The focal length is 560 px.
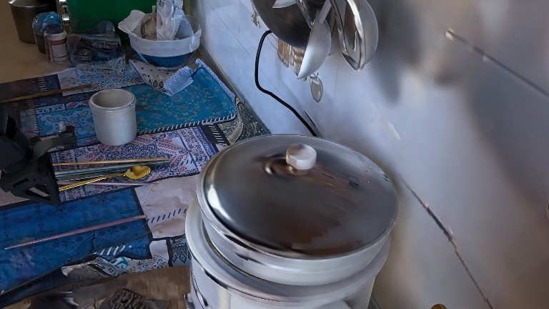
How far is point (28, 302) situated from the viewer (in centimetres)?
83.8

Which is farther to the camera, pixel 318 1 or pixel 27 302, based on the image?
pixel 27 302

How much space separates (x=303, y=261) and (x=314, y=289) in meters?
0.054

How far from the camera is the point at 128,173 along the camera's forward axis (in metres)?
1.115

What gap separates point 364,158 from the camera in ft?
2.475

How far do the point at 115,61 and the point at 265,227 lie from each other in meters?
0.965

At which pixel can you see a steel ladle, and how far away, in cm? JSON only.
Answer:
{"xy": [314, 57], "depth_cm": 69.7}

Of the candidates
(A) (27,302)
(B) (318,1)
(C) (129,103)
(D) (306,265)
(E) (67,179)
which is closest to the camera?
(D) (306,265)

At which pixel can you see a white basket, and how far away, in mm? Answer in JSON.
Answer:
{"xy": [182, 46], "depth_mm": 1433}

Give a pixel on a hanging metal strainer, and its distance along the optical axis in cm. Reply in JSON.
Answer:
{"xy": [367, 21], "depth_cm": 57.8}

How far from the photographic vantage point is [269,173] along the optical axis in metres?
0.680

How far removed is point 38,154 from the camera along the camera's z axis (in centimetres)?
90.4

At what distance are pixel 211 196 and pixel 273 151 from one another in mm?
106

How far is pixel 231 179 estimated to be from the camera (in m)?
0.680

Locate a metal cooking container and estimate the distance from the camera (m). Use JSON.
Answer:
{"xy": [224, 244], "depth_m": 0.647}

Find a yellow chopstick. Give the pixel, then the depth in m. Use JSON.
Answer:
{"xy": [92, 162], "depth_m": 1.152}

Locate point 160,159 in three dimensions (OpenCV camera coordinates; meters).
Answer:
(-0.240, 0.011, 1.172)

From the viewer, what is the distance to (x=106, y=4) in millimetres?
1525

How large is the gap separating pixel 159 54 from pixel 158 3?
0.415 feet

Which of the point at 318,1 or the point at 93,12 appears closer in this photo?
the point at 318,1

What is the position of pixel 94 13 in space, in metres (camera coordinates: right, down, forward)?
(-0.493, -0.387, 1.525)

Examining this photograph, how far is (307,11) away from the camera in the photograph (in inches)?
26.47

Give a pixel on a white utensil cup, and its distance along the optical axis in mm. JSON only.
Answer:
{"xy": [108, 119], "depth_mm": 1167}
